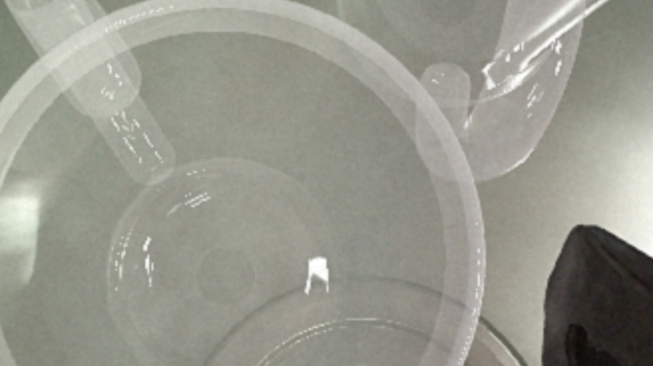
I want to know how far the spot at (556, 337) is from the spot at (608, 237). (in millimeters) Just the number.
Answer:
14
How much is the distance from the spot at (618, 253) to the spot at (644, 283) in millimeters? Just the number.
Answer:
8
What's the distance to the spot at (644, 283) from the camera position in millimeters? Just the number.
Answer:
82
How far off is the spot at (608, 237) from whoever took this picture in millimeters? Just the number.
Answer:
94
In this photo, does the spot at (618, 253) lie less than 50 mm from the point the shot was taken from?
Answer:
no
